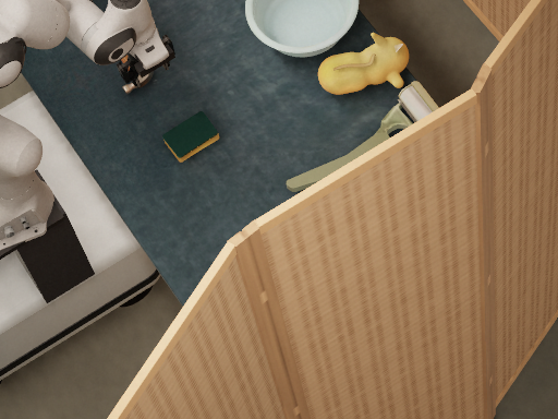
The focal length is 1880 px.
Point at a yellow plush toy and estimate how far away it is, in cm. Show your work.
Location: (391, 54)
Endpoints: (319, 67), (408, 58)
Apparent span = √((408 - 319)² + (67 - 58)²) = 89 px
True span ≈ 20.9 cm
Depth = focal length · true span / apparent span = 1880 · 20.9 / 89 = 441.5 cm
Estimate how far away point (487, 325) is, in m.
4.196
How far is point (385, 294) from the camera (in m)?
3.714
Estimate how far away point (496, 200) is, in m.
3.755
